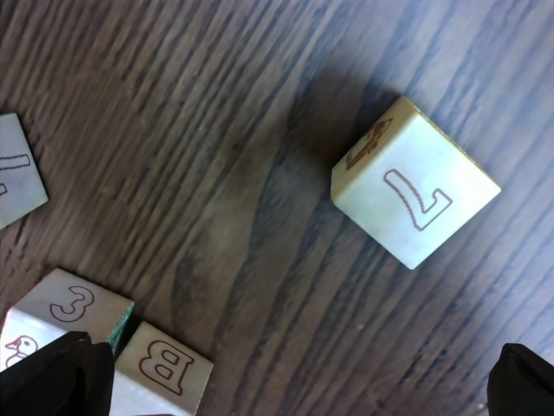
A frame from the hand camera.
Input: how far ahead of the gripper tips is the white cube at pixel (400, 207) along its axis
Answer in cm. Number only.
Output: 4.4
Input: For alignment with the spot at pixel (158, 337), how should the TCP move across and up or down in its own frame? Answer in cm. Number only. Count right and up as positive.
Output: [-4.9, -5.4]
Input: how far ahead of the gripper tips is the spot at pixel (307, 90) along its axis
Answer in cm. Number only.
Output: 7.9
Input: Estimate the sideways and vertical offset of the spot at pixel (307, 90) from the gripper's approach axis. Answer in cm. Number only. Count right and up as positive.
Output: [0.2, 3.0]
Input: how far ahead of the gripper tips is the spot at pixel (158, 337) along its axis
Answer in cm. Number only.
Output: 6.6
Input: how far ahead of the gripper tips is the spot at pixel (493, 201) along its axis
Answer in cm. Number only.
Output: 7.1
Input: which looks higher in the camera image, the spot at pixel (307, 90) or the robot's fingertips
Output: the spot at pixel (307, 90)
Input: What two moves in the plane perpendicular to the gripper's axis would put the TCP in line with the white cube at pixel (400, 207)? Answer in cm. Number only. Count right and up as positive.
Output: [2.5, 1.1]
